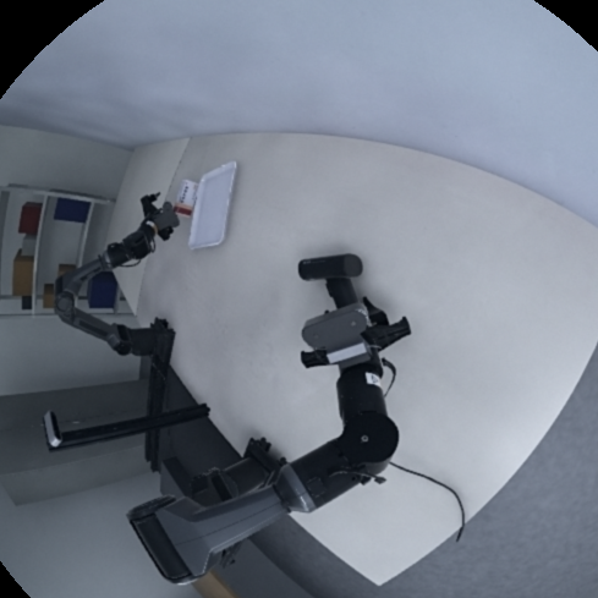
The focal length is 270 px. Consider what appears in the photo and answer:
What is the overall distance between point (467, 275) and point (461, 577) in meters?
1.711

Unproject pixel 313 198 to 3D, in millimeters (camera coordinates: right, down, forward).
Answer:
(29, -214, 553)

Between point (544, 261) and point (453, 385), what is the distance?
0.248 meters

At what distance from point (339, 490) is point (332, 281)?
32.1 cm

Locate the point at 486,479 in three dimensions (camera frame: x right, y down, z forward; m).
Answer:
(0.307, 0.291, 0.297)

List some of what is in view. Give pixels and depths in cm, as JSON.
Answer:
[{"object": "white tray", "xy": [214, 204], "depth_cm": 77.5}, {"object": "black barcode scanner", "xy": [330, 269], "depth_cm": 43.2}]

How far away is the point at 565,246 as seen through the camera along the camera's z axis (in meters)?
0.262

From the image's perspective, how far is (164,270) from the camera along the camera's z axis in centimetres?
97.1

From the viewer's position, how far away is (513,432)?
0.287 meters

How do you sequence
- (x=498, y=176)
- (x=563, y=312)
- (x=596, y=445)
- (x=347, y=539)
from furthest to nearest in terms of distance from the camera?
(x=596, y=445)
(x=347, y=539)
(x=498, y=176)
(x=563, y=312)

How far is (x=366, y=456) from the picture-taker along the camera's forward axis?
21.8cm

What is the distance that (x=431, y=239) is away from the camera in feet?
1.318

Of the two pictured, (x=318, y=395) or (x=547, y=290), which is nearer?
(x=547, y=290)

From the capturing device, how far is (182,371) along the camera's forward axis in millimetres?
846

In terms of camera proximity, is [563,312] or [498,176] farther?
[498,176]

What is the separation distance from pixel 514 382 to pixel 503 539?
1.275m

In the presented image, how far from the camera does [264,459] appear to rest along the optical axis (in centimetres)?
54.4

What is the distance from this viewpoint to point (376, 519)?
1.326ft
